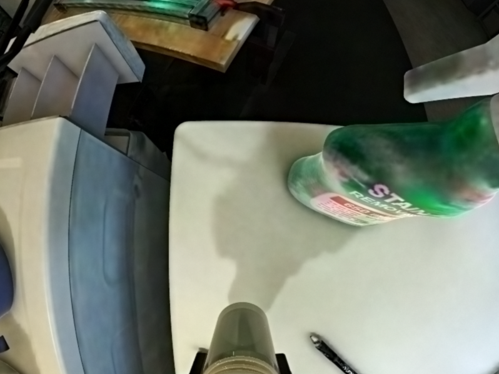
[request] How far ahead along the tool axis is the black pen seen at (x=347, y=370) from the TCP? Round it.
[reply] ~9cm
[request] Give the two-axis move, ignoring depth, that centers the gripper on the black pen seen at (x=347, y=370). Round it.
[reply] right 13cm and down 9cm
